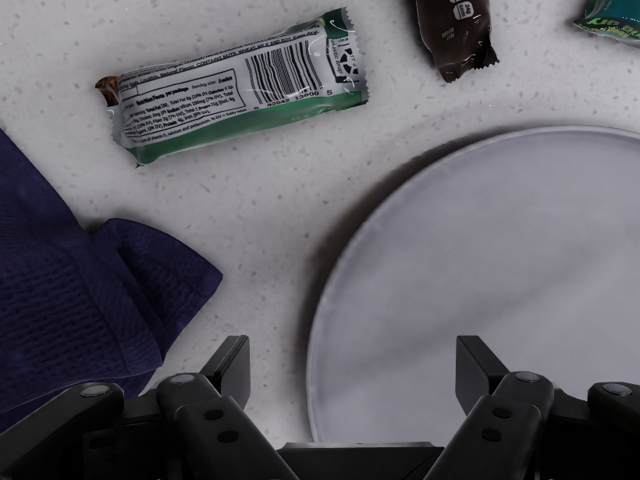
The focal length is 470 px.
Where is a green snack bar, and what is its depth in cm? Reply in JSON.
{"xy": [307, 83], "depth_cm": 22.4}
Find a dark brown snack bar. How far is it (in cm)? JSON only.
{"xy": [444, 7], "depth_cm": 22.1}
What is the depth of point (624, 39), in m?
0.237
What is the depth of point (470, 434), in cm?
8.1
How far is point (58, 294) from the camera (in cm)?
21.8
